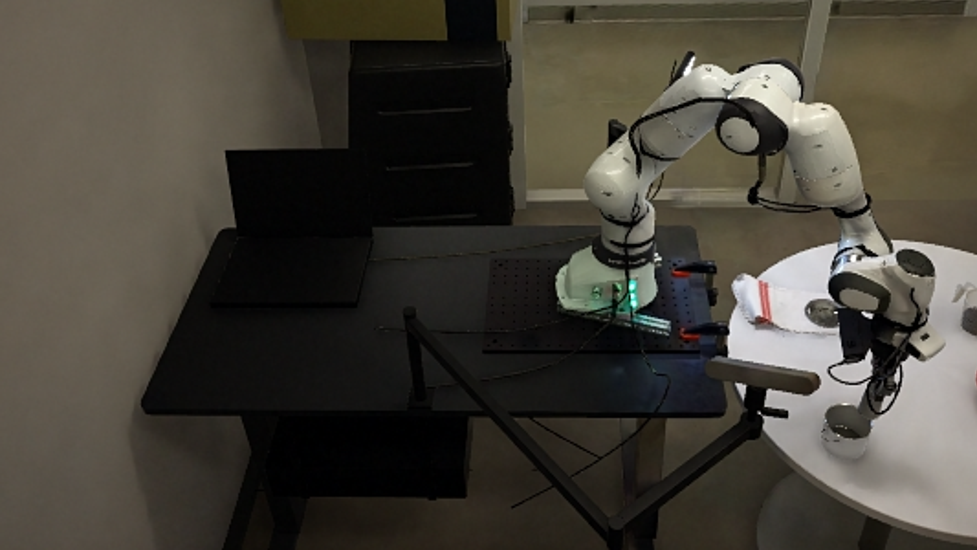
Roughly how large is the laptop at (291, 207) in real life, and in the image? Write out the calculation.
Real size ≈ 38.4 cm
Edge pixels: (291, 148), (291, 307)
Apparent size = 307 − 148 = 159 px
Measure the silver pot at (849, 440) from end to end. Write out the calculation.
Real size ≈ 11.2 cm
Edge pixels: (835, 456), (854, 406)
Apparent size = √((854 − 835)² + (456 − 406)²) = 53 px
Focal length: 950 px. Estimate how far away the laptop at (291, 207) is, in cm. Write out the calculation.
Depth = focal length × real size ÷ apparent size = 950 × 38.4 ÷ 159 = 229.4 cm
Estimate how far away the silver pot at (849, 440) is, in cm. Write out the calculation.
Depth = focal length × real size ÷ apparent size = 950 × 11.2 ÷ 53 = 200.8 cm
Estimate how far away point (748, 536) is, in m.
2.65
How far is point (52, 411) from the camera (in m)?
1.69
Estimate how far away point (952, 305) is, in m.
2.31
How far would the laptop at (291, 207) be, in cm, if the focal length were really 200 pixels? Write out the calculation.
Depth = focal length × real size ÷ apparent size = 200 × 38.4 ÷ 159 = 48.3 cm
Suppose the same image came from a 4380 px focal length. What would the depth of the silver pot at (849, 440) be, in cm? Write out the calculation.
Depth = focal length × real size ÷ apparent size = 4380 × 11.2 ÷ 53 = 925.6 cm
